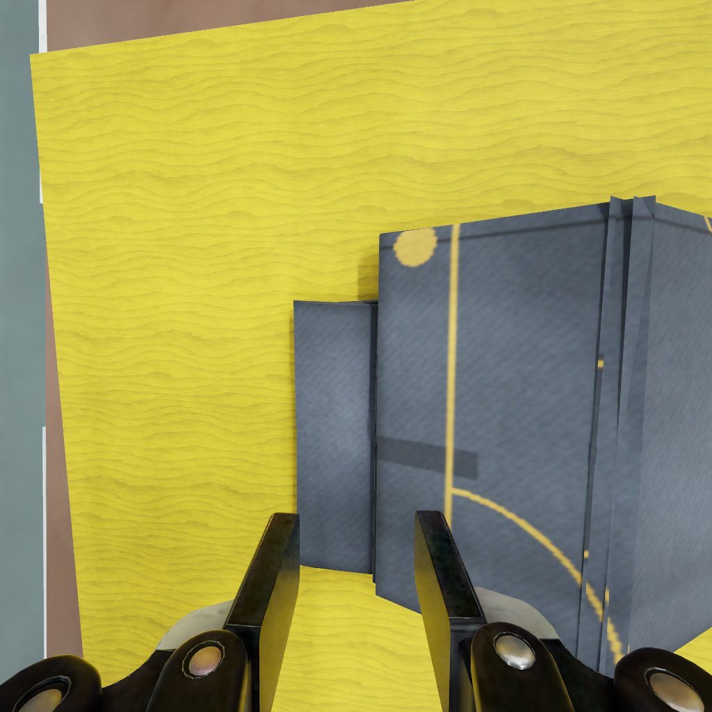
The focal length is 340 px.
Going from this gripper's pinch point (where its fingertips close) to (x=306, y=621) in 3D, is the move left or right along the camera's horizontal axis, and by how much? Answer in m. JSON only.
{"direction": "left", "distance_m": 0.028}

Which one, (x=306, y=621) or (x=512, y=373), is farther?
(x=306, y=621)

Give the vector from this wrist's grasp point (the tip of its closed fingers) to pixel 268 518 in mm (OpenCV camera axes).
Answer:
(-48, 30, 82)

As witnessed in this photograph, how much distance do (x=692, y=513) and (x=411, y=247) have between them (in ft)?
0.45

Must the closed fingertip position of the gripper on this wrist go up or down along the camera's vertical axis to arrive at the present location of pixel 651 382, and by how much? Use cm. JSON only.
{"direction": "up", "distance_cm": 4.6}

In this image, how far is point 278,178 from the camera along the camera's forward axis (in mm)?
164

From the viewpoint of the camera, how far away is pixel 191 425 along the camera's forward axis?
0.18m

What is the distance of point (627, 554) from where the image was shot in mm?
104

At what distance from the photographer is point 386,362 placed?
0.447 feet

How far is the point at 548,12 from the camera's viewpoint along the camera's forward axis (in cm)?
14.4

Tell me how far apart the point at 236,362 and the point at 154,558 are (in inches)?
4.74

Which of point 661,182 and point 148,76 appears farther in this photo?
point 148,76

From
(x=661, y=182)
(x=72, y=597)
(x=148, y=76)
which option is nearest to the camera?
(x=661, y=182)

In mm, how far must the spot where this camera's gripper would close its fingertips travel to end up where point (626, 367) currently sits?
92

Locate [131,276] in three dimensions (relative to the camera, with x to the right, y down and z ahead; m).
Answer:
(-0.116, -0.041, 0.177)

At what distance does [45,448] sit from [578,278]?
1.368 feet

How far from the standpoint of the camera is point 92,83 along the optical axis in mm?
171

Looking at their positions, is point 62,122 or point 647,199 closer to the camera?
point 647,199

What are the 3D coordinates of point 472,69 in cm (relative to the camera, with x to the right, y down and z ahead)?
(5.1, -12.4, 14.9)

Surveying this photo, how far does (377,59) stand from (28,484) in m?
1.65

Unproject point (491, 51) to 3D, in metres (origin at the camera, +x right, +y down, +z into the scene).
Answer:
(0.058, -0.131, 0.148)

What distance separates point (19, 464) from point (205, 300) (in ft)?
5.06

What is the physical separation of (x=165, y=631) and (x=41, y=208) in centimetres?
142.8

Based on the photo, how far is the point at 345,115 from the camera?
0.517 feet

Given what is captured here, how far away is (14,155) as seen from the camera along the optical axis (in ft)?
3.60

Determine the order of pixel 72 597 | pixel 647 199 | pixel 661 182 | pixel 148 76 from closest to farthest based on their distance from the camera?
pixel 647 199
pixel 661 182
pixel 148 76
pixel 72 597

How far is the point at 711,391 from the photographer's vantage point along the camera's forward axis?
0.390ft
